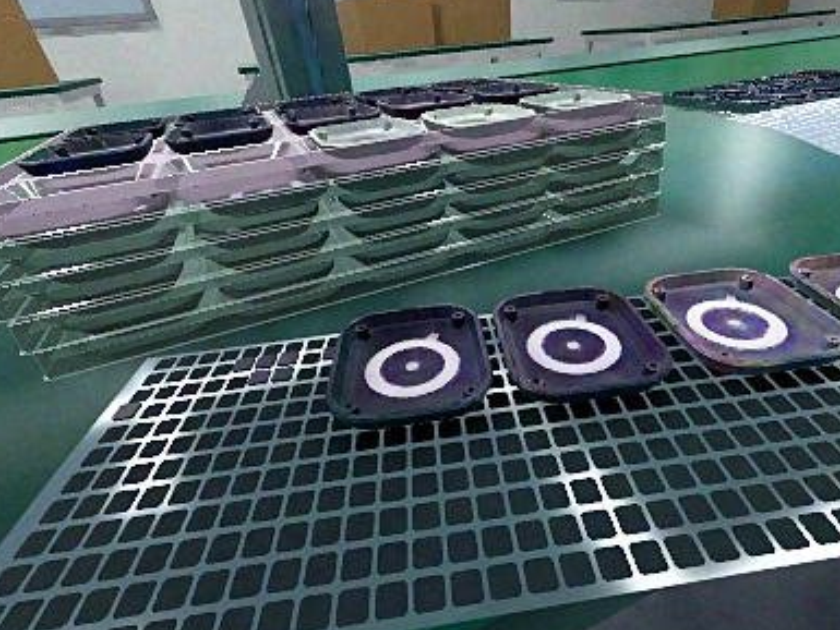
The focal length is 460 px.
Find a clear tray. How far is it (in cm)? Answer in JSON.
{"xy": [193, 325], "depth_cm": 13.6}
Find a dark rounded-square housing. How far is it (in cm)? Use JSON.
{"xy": [415, 349], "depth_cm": 11.9}
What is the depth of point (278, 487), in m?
0.09
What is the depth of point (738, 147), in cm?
28.5
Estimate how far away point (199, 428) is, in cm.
10.4
